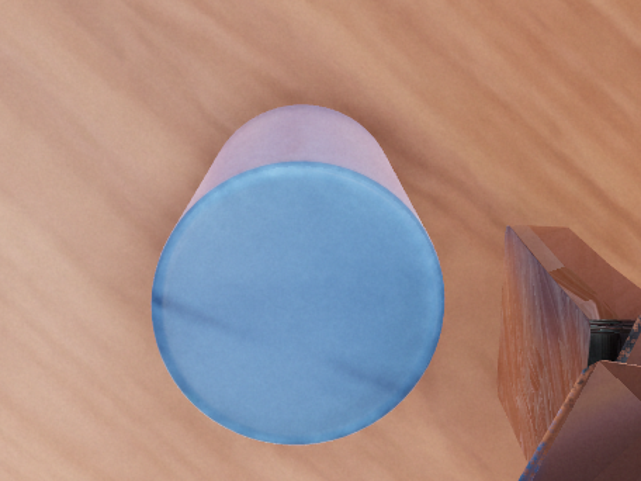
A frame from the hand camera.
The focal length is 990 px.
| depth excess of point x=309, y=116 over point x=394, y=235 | 1.6 inches |
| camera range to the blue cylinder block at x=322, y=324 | 3.9 inches |
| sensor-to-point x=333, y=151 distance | 4.2 inches |
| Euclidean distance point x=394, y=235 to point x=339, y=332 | 0.4 inches |
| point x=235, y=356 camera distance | 4.0 inches |
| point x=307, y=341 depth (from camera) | 3.9 inches |
